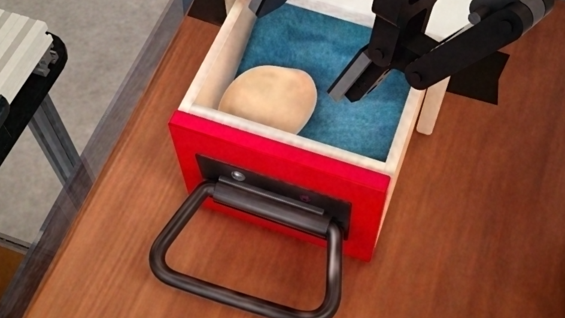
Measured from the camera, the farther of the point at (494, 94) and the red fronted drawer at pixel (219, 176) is the point at (494, 94).
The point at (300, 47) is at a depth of 40.6 centimeters.
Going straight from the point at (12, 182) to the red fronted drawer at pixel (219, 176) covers 91.3 centimeters.
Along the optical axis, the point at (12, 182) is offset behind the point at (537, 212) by 76.6 centimeters.
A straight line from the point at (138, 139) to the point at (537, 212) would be 24.5 centimeters long.
